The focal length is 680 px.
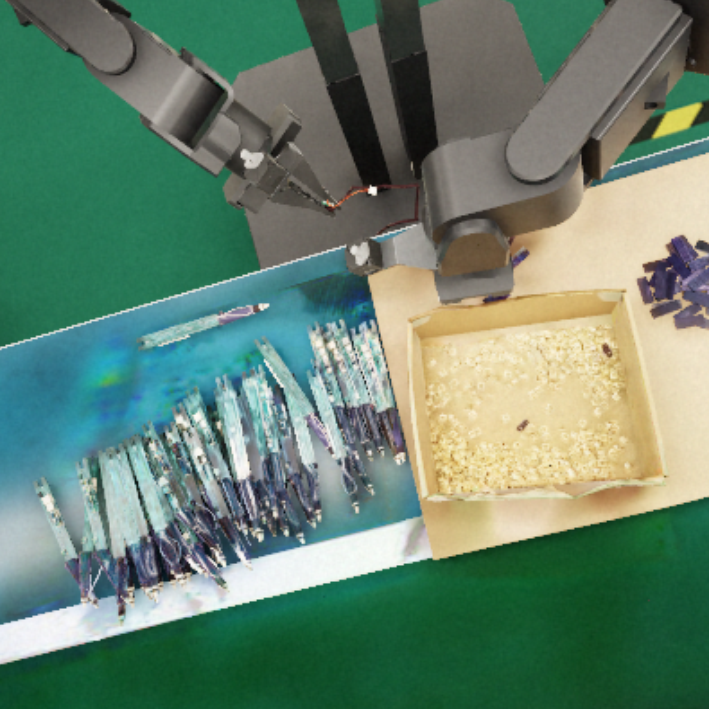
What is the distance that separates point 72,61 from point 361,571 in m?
1.609

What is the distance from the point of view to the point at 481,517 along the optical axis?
0.654 metres

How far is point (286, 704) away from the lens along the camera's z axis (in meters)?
0.657

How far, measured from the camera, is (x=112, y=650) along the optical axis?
699mm

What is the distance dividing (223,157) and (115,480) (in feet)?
1.081

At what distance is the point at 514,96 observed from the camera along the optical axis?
1267 mm

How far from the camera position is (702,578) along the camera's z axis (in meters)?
0.612

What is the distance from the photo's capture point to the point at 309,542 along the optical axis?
0.682m

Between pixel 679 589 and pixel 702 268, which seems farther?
pixel 702 268

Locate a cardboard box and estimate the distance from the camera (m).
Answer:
(510, 345), 0.681 m

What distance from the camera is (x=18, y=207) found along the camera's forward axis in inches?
66.98

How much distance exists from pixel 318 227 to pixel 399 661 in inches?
32.93

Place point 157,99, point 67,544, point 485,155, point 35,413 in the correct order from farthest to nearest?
point 35,413 → point 67,544 → point 157,99 → point 485,155

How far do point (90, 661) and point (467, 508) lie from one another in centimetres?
41.4

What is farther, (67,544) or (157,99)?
(67,544)

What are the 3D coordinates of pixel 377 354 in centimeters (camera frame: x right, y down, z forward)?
(2.5, 0.1, 70.2)

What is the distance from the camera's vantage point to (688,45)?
475mm

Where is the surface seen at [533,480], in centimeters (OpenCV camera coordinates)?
(17.3, 12.1, 64.7)
